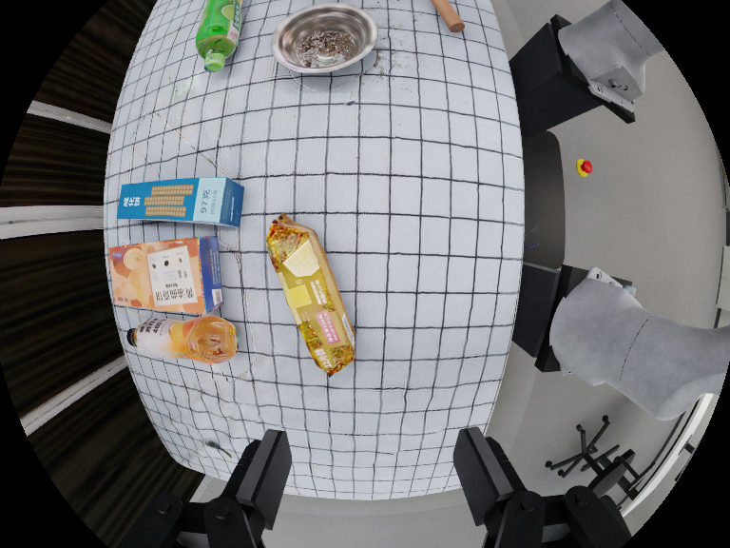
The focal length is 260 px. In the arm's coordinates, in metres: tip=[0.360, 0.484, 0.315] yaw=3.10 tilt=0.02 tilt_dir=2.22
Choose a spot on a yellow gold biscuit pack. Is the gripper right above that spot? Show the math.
Yellow gold biscuit pack: at (320, 335)
Going straight down, the gripper lands at: (365, 298)
Gap right in the picture: about -0.049 m
Gap up in the picture: about -0.027 m
Picture right, in the arm's axes = (cos(yaw), sin(yaw)) = (cos(3.10), sin(3.10)) = (-0.999, 0.042)
Picture up, in the arm's axes = (-sin(yaw), cos(yaw)) = (-0.042, -0.999)
Move = gap right * picture right + gap up * picture up = -0.049 * (-0.999, 0.042) + (-0.027) * (-0.042, -0.999) = (0.050, 0.025) m
New position = tip + move = (0.360, 0.484) + (0.050, 0.025) = (0.410, 0.509) m
Length of the move = sqrt(0.050^2 + 0.025^2) = 0.056 m
Lined up (within 0.02 m)? 0.056 >= 0.02, so no
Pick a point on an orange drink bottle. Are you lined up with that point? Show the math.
Orange drink bottle: at (172, 334)
Going straight down, the gripper lands at: (365, 298)
Gap right in the picture: about -0.256 m
Gap up in the picture: about -0.042 m
Picture right, in the arm's axes = (cos(yaw), sin(yaw)) = (cos(3.10), sin(3.10)) = (-0.999, 0.042)
Picture up, in the arm's axes = (-sin(yaw), cos(yaw)) = (-0.042, -0.999)
Move = gap right * picture right + gap up * picture up = -0.256 * (-0.999, 0.042) + (-0.042) * (-0.042, -0.999) = (0.258, 0.031) m
New position = tip + move = (0.360, 0.484) + (0.258, 0.031) = (0.618, 0.515) m
Length of the move = sqrt(0.258^2 + 0.031^2) = 0.260 m
Lined up (within 0.02 m)? 0.260 >= 0.02, so no
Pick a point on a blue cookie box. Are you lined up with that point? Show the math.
Blue cookie box: at (174, 195)
Going straight down, the gripper lands at: (365, 298)
Gap right in the picture: about -0.234 m
Gap up in the picture: about 0.135 m
Picture right, in the arm's axes = (cos(yaw), sin(yaw)) = (cos(3.10), sin(3.10)) = (-0.999, 0.042)
Picture up, in the arm's axes = (-sin(yaw), cos(yaw)) = (-0.042, -0.999)
Move = gap right * picture right + gap up * picture up = -0.234 * (-0.999, 0.042) + 0.135 * (-0.042, -0.999) = (0.228, -0.145) m
New position = tip + move = (0.360, 0.484) + (0.228, -0.145) = (0.588, 0.339) m
Length of the move = sqrt(0.228^2 + (-0.145)^2) = 0.270 m
Lined up (within 0.02 m)? 0.270 >= 0.02, so no
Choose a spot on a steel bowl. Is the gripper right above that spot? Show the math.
Steel bowl: at (357, 22)
Going straight down, the gripper lands at: (365, 298)
Gap right in the picture: about -0.011 m
Gap up in the picture: about 0.369 m
Picture right, in the arm's axes = (cos(yaw), sin(yaw)) = (cos(3.10), sin(3.10)) = (-0.999, 0.042)
Picture up, in the arm's axes = (-sin(yaw), cos(yaw)) = (-0.042, -0.999)
Move = gap right * picture right + gap up * picture up = -0.011 * (-0.999, 0.042) + 0.369 * (-0.042, -0.999) = (-0.005, -0.369) m
New position = tip + move = (0.360, 0.484) + (-0.005, -0.369) = (0.355, 0.115) m
Length of the move = sqrt((-0.005)^2 + (-0.369)^2) = 0.369 m
Lined up (within 0.02 m)? 0.369 >= 0.02, so no
